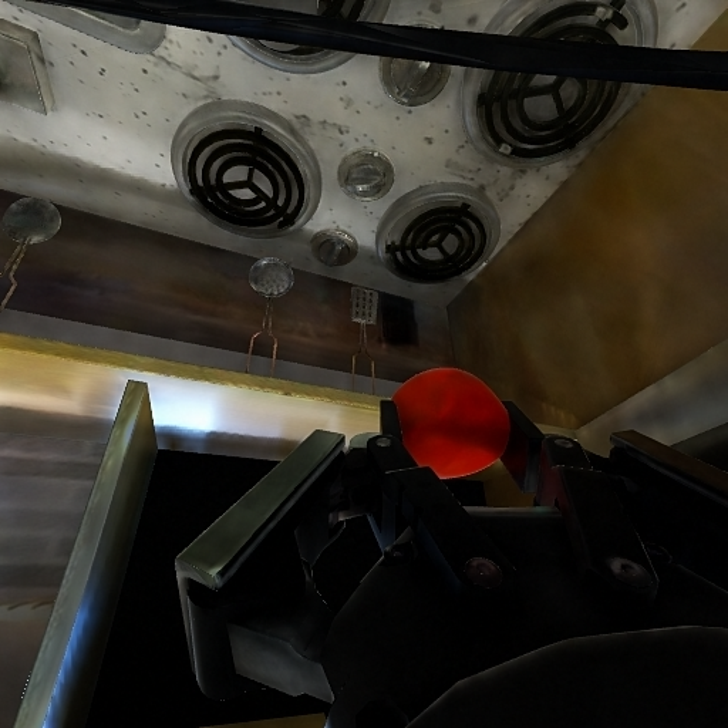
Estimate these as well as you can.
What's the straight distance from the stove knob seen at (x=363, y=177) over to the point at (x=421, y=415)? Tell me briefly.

Just about 28.8cm.

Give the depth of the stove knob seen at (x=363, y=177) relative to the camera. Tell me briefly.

Approximately 35.7cm.

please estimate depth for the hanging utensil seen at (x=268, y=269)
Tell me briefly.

Approximately 38.3cm.

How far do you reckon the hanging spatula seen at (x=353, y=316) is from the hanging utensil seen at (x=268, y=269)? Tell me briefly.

Best guess: 9.6cm.

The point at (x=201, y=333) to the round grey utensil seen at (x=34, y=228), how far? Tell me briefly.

Close to 14.9cm.

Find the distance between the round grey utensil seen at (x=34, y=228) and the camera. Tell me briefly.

About 31.2cm from the camera.

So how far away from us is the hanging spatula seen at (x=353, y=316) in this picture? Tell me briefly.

39.9cm, roughly.

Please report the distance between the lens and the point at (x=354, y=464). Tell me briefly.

Roughly 12.0cm from the viewpoint.

